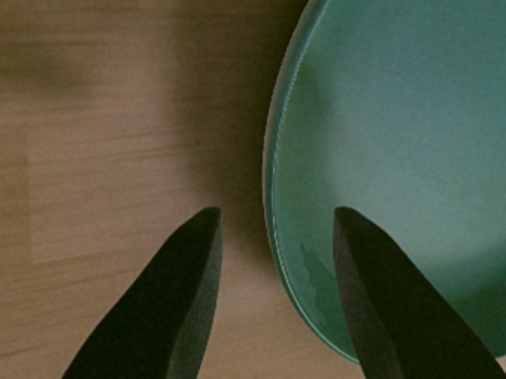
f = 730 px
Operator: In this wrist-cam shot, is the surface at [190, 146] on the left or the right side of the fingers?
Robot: left
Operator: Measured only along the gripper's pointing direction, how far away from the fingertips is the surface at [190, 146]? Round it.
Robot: 3 centimetres
